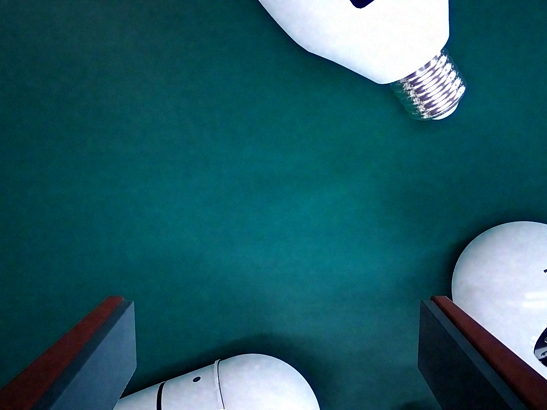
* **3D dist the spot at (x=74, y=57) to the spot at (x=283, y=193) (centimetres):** 11
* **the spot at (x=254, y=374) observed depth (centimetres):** 24
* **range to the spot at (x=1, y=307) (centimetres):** 24
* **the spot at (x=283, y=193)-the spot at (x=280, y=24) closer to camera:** spot at (x=280, y=24)
